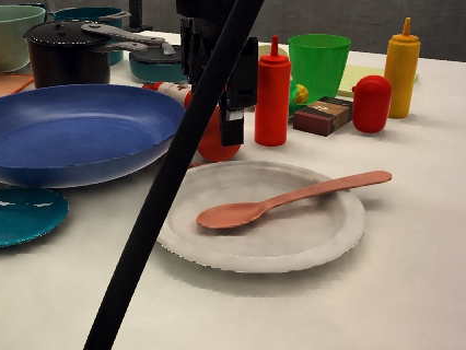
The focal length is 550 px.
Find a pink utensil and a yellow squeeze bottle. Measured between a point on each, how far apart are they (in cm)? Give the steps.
Pink utensil: at (232, 218), depth ≈ 45.4 cm
Yellow squeeze bottle: at (408, 56), depth ≈ 63.1 cm
Offset across the image ≈ 27.5 cm
Depth offset = 63.1 − 45.4 = 17.7 cm
Straight-line distance = √(offset across the image² + depth offset²) = √(27.5² + 17.7²) = 32.7 cm
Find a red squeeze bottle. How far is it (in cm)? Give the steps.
Pixel: (269, 100)
Edges: (269, 146), (276, 36)
Span in the image = √((276 − 269)² + (146 − 36)²) = 110 px
True span ≈ 11.5 cm
Distance = focal length × true span / span in the image = 550 × 11.5 / 110 = 57.5 cm
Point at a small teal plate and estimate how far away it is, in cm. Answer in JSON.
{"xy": [34, 217], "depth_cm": 46.8}
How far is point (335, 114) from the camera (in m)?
0.627
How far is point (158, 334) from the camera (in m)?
0.340
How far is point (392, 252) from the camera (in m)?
0.414
